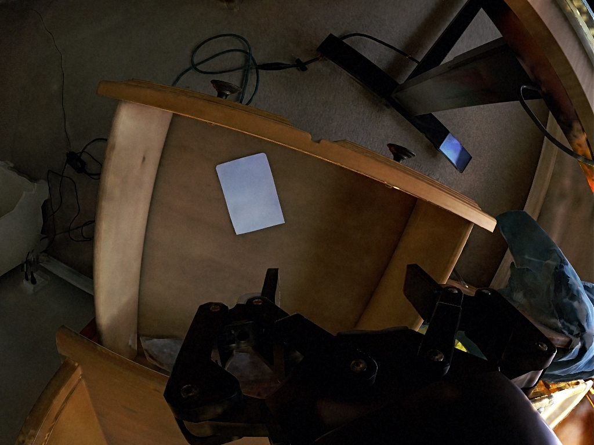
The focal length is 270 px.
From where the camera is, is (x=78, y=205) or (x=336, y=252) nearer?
(x=336, y=252)

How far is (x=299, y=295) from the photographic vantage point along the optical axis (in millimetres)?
341

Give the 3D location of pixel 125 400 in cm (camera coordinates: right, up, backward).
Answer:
(-18.2, -18.8, -19.5)

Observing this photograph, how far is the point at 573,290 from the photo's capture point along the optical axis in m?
0.20

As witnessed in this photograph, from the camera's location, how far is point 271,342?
0.12 metres

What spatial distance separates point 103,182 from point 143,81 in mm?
91

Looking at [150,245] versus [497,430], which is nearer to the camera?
[497,430]

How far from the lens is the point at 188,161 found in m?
0.29

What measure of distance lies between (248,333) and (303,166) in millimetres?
220

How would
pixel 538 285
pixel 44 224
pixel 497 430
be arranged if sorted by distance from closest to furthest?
pixel 497 430 < pixel 538 285 < pixel 44 224

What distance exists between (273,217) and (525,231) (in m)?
0.42

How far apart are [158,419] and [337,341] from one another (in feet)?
0.88

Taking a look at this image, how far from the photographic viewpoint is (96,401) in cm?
19.9

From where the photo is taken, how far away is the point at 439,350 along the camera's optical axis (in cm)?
7.1

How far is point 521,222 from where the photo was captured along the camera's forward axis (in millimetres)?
357

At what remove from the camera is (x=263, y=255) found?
323 mm

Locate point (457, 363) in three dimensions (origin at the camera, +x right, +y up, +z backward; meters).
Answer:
(0.055, -0.049, -0.071)
